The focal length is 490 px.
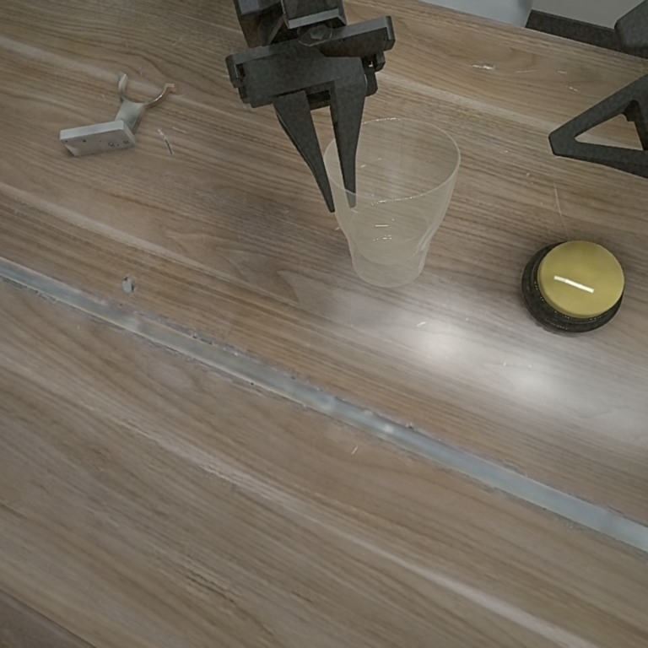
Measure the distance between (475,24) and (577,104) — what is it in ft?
0.486

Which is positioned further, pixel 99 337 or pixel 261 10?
pixel 99 337

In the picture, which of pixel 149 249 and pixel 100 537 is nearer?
pixel 100 537

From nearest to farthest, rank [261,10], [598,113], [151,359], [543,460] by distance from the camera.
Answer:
[261,10]
[598,113]
[543,460]
[151,359]

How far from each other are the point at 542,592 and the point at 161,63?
67.1 centimetres

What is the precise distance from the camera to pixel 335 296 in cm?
48.3

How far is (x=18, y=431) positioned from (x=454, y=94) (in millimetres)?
567

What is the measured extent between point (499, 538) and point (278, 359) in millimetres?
248

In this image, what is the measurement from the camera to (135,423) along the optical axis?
46.9 cm

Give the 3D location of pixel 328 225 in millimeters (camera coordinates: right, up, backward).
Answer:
(5, 101, -503)

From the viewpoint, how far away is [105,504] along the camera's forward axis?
0.452m

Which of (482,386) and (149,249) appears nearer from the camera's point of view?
(482,386)

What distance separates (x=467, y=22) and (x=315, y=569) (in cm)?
59.3

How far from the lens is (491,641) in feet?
1.289

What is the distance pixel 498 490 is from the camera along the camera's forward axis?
422mm

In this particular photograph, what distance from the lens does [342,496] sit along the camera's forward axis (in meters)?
0.433

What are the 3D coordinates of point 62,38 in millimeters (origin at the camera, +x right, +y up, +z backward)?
(-324, 355, -606)

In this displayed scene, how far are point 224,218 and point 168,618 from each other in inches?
14.96

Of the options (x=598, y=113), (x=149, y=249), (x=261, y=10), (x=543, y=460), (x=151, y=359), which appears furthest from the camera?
(x=149, y=249)

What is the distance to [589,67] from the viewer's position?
0.522 meters

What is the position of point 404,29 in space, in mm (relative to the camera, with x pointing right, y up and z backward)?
(92, 337, -559)

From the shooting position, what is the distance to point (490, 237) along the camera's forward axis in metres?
0.483

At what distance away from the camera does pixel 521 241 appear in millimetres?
478
